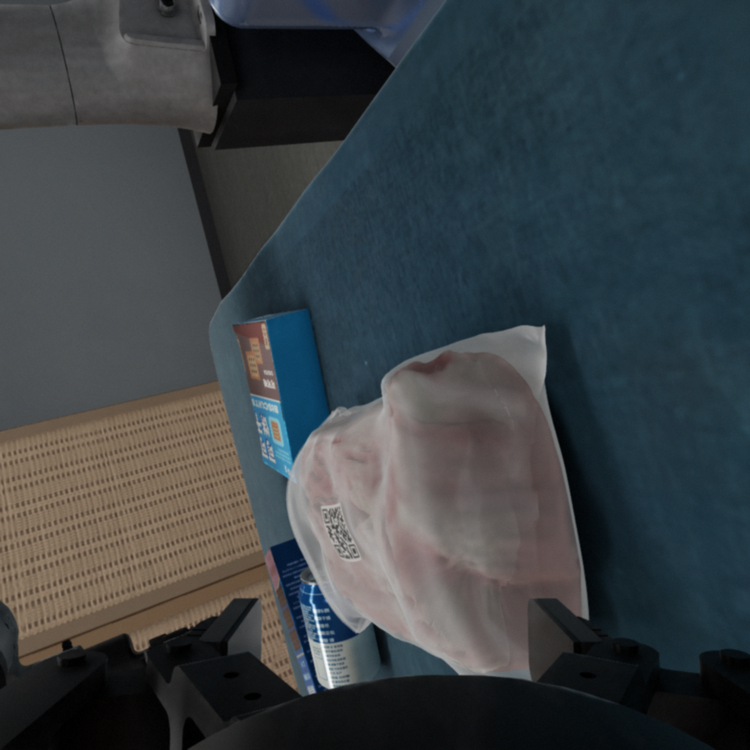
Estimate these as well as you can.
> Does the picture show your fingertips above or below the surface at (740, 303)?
The fingertips appear below the surface at (740, 303) in the picture.
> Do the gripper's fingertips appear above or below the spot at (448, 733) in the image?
The gripper's fingertips appear above the spot at (448, 733) in the image.
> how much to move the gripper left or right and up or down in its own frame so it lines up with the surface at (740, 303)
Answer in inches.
The sideways and vertical offset from the gripper's axis to the surface at (740, 303) is 4.4 in right and 3.8 in up.
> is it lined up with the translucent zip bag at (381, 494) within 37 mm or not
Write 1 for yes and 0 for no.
1
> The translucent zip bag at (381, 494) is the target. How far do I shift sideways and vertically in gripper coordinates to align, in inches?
Move the gripper 0.1 in left and 0.9 in up.
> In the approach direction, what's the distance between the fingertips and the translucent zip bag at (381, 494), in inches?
Approx. 5.4 in.
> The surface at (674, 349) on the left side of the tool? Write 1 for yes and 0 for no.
0
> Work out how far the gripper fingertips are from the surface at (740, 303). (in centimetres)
About 14.8 cm.
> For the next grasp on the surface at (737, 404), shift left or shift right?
The surface at (737, 404)? right.
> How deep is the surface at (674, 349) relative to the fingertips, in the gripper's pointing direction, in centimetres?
That'd be 4.7 cm.
